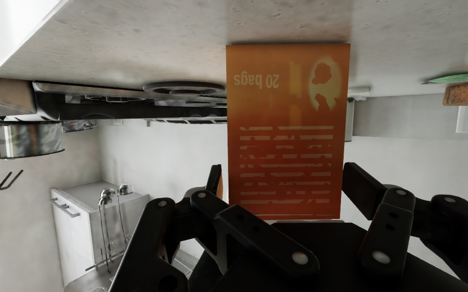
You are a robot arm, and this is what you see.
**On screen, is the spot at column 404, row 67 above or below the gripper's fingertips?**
The spot at column 404, row 67 appears above the gripper's fingertips in the picture.

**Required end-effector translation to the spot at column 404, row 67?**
You'd move 119 mm right, 74 mm up and 55 mm forward.

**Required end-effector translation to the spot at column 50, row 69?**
You'd move 191 mm left, 72 mm up and 39 mm forward.

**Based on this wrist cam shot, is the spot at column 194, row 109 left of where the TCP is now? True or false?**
True

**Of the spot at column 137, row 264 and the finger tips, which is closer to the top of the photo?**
The finger tips are nearer the top of the photo than the spot at column 137, row 264.

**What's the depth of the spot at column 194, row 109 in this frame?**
It's roughly 430 mm from the lens.

